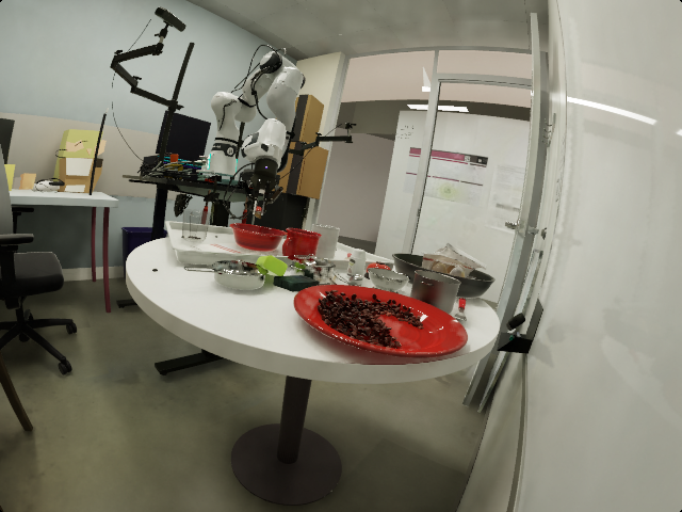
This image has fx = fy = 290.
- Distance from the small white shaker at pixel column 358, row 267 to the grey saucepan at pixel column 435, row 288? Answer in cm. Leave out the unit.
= 22.6
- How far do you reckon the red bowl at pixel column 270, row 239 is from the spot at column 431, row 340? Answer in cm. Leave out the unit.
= 49.5
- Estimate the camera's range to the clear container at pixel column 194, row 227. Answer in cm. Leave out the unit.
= 68.9
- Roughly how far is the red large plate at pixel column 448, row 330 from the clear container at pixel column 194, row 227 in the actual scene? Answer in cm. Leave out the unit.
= 63.4
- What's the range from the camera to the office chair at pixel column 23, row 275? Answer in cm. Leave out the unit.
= 70.5
